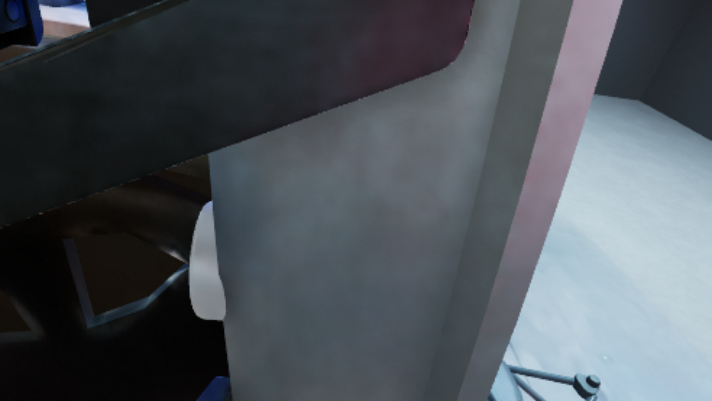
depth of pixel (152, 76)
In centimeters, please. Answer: I'd estimate 3.0 centimeters.
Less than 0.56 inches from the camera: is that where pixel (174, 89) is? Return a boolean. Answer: False
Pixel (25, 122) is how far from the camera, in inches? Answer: 1.2 inches.
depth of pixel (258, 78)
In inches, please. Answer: Around 1.2 inches.
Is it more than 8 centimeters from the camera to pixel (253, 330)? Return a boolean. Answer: False
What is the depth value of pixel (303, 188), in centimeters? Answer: Roughly 4.6 centimeters.
